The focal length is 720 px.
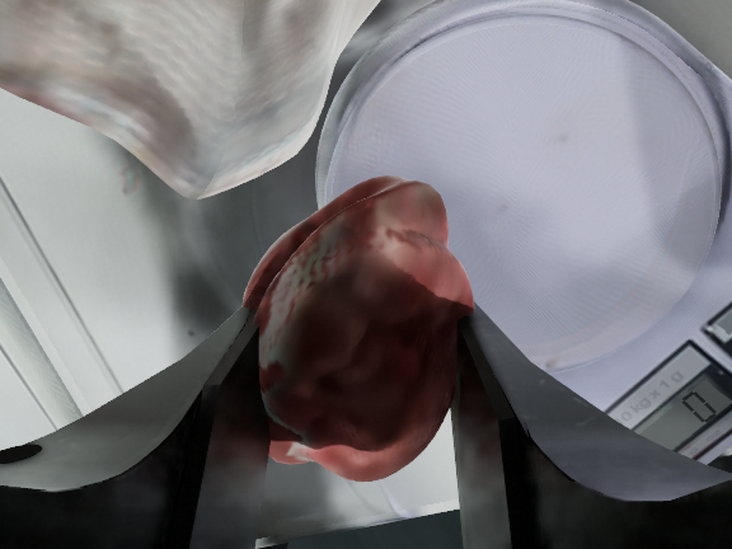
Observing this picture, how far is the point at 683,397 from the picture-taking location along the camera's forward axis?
30.5cm

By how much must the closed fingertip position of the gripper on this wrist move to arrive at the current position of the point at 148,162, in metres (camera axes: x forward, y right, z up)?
(0.081, -0.067, 0.039)

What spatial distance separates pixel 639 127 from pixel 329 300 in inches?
6.88

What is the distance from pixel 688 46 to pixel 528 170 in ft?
0.228

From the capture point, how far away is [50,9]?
238mm

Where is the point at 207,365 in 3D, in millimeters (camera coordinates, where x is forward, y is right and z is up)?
(107, -23, -13)

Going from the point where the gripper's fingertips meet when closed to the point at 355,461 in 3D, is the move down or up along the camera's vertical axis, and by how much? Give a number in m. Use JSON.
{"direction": "down", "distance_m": 0.033}

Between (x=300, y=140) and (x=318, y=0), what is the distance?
54 millimetres

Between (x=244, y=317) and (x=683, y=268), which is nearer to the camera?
(x=244, y=317)

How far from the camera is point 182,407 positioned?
93 mm

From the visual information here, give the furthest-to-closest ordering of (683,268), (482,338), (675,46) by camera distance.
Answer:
(683,268), (675,46), (482,338)

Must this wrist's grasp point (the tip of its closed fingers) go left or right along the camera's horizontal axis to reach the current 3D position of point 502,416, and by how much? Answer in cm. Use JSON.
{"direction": "right", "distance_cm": 1.8}

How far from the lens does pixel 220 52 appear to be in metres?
0.254

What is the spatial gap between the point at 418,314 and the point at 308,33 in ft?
0.496

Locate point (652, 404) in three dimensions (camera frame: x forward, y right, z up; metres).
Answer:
(0.308, 0.125, -0.057)

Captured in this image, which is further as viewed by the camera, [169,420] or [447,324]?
[447,324]

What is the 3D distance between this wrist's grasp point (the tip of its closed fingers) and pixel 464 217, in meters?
0.135

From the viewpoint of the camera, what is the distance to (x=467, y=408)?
0.121 metres

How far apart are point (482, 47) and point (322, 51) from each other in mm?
56

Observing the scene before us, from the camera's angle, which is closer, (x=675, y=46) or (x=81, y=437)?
(x=81, y=437)

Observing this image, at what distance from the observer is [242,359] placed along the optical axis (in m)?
0.109

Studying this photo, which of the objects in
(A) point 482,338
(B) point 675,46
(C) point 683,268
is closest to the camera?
(A) point 482,338

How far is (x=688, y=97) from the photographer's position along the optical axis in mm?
243

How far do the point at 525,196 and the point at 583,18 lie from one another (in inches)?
2.54

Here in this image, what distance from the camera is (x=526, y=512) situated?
0.279ft

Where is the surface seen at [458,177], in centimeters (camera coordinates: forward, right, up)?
(26.6, 3.4, 3.6)

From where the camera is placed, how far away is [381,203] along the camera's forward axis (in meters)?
0.123
